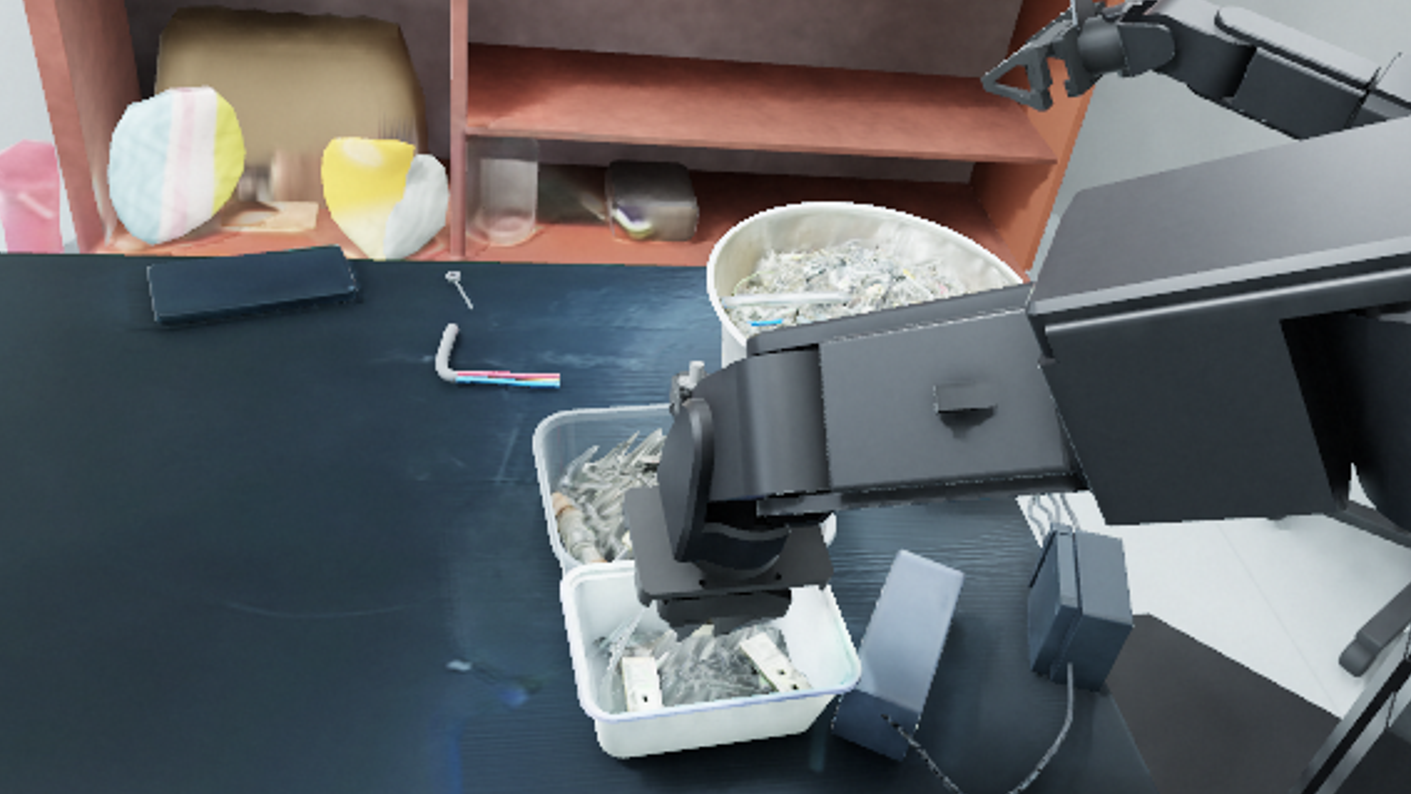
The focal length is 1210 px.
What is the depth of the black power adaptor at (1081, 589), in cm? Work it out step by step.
True span ~ 10.6 cm
Opposite edges: (1081, 530), (1081, 688)
Apparent span = 688 - 530 = 158 px
Distance = focal length * true span / apparent span = 1210 * 10.6 / 158 = 81.2 cm
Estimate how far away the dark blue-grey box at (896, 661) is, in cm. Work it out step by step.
True span ~ 13.3 cm
Opposite edges: (865, 746), (934, 562)
Apparent span = sqrt((934 - 865)**2 + (746 - 562)**2) = 197 px
Distance = focal length * true span / apparent span = 1210 * 13.3 / 197 = 81.7 cm
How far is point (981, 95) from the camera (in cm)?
250.0
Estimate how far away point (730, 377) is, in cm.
52.0
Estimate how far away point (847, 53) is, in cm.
248.3
